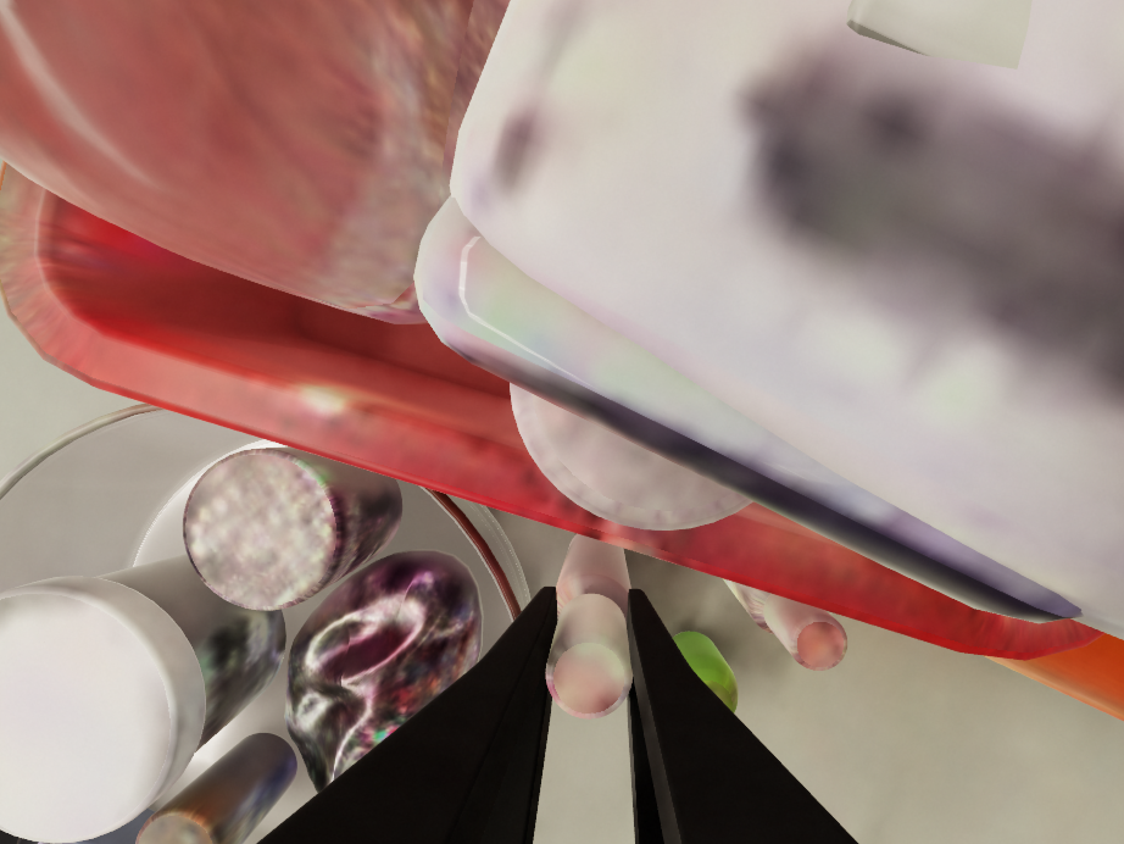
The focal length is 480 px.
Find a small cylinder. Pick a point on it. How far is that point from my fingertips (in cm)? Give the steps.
Where the fingertips would meet: at (592, 609), depth ≈ 11.0 cm
Small cylinder: at (182, 826), depth ≈ 16.1 cm
Ahead = object depth - fingertip depth = 16.1 - 11.0 = 5.1 cm
Right of the fingertips ≈ -13.8 cm
Down from the fingertips ≈ 9.1 cm
Distance = √(ahead² + right² + down²) = √(5.1² + (-13.8)² + 9.1²) = 17.3 cm
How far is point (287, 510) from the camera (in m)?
0.15
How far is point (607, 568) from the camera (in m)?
0.13
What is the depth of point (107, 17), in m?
0.07
